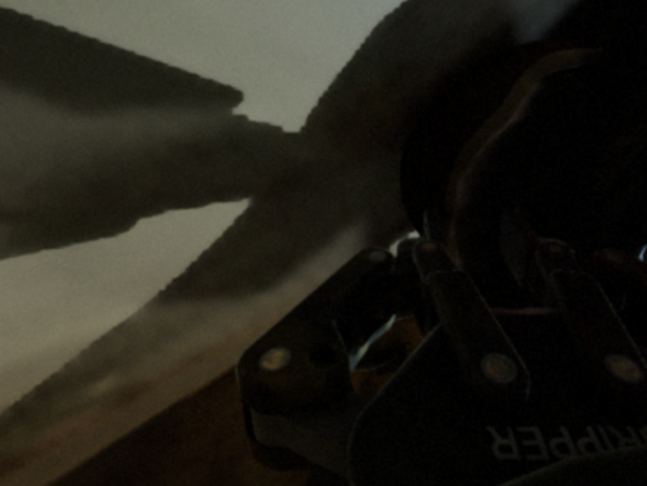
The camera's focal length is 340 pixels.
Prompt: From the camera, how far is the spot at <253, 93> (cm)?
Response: 10.3 centimeters

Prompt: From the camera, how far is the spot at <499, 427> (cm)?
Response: 6.3 centimeters

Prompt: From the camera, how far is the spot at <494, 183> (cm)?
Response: 30.3 centimeters

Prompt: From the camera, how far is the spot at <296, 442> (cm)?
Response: 8.4 centimeters

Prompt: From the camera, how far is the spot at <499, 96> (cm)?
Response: 12.0 centimeters

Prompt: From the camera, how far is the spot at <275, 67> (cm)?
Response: 9.7 centimeters

